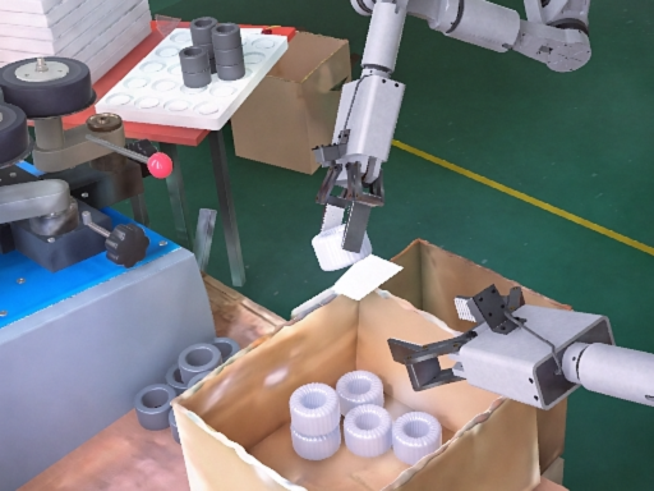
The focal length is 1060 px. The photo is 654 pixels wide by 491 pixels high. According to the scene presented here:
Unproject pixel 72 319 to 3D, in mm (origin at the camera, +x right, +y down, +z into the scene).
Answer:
(-331, 95, 1383)

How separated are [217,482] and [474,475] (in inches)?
12.43

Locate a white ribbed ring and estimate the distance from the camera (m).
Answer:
(371,434), 1.388 m

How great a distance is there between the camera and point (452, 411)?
141.6 cm

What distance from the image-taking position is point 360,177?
4.008 feet

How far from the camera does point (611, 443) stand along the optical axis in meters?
2.377

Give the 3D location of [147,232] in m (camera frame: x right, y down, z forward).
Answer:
(-0.262, -0.020, 1.555)

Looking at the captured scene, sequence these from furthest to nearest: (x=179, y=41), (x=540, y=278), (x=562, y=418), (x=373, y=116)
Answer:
(x=540, y=278) → (x=179, y=41) → (x=562, y=418) → (x=373, y=116)

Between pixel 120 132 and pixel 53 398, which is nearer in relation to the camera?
pixel 53 398

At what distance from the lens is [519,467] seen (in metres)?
1.307

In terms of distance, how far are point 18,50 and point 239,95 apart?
18.97 inches

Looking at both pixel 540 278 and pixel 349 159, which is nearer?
pixel 349 159

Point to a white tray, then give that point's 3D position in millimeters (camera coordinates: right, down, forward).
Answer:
(165,99), at (-338, -306, 2221)

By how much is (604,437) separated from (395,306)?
117.5 cm

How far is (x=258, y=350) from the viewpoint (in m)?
1.363

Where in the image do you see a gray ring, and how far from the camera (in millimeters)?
(225, 58), 2232 millimeters

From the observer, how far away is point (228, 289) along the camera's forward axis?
1.744m

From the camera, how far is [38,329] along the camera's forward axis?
134.8 centimetres

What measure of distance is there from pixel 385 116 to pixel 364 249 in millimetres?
157

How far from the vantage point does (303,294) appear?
2.905 m
